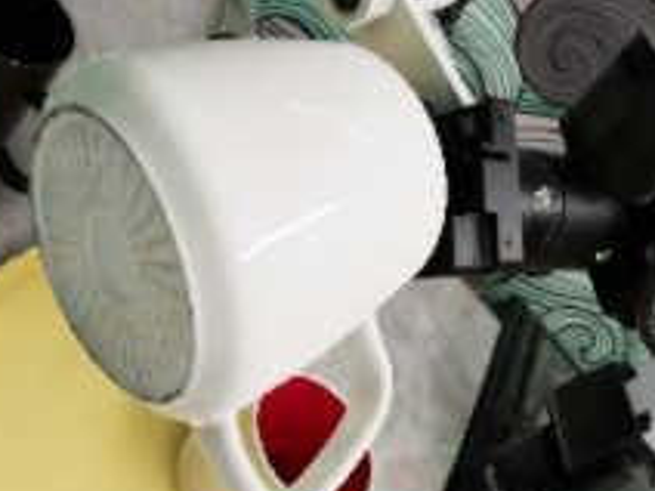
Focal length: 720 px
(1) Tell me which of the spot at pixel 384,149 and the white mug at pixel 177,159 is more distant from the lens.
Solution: Farther: the spot at pixel 384,149
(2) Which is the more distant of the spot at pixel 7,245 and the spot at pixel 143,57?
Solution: the spot at pixel 7,245
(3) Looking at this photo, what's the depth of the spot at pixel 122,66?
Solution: Around 15.0 cm.
